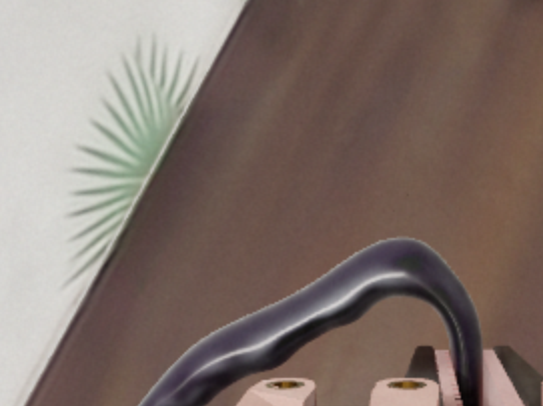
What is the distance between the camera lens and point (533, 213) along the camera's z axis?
381 mm

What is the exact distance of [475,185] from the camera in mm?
398

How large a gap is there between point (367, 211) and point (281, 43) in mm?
122

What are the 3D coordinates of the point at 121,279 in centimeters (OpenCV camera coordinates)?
(-7.2, 3.7, 43.7)

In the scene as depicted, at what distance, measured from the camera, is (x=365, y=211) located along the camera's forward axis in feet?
1.35

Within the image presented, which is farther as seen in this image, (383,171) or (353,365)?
(383,171)

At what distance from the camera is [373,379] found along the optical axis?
36.8 cm

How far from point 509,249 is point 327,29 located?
16.9 cm

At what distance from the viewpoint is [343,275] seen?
18.0cm

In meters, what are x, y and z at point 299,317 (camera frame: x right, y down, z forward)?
(0.006, 0.023, 0.179)

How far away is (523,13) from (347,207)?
0.14 m

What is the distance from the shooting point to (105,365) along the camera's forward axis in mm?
415

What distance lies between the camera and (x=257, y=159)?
447 millimetres

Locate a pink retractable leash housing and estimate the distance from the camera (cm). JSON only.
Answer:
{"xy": [339, 303], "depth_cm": 17.7}

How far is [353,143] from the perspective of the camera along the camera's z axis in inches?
17.04

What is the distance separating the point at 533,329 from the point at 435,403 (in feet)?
0.84
